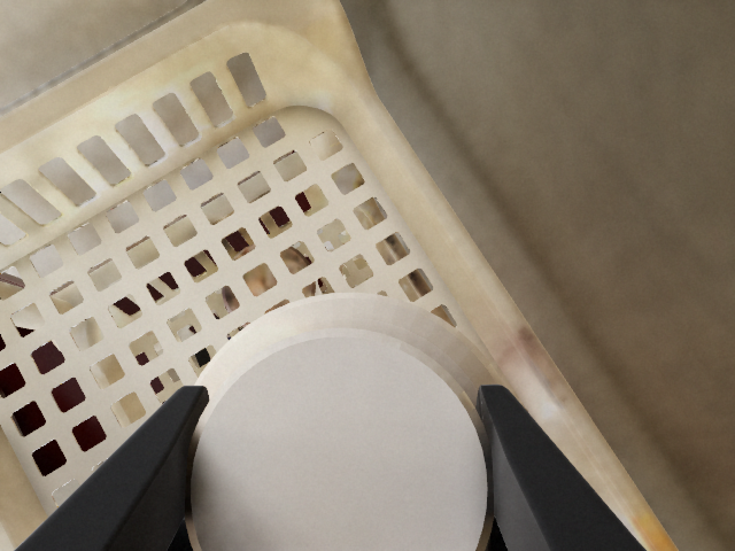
Measured from the camera, the point at (503, 435) is 7 centimeters away.
The Euclidean distance from the point at (102, 403) to the point at (725, 175) measures 19 centimeters.
In this image, the depth of the point at (213, 426) is roughly 8 centimeters.
The estimated depth of the point at (422, 524) from the camera is 7 centimeters.
From the lens, the point at (170, 2) is about 29 centimeters away.
